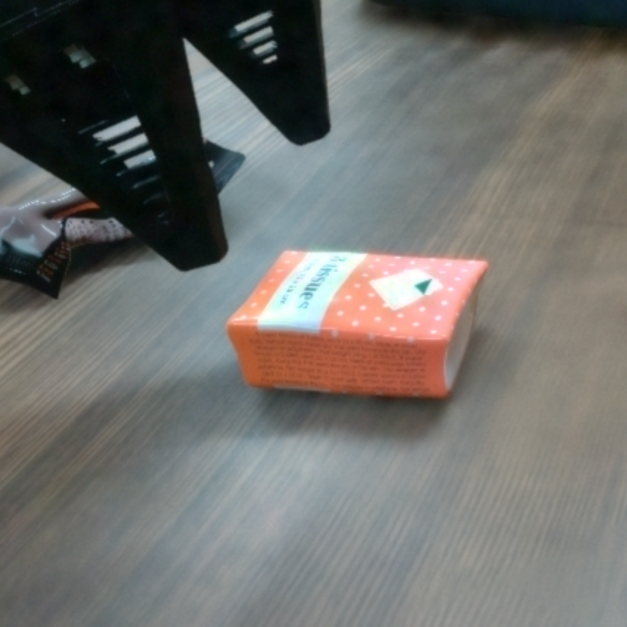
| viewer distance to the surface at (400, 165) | 478 millimeters |
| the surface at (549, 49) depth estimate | 582 millimeters |
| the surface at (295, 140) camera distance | 345 millimeters |
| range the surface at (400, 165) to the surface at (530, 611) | 275 millimeters |
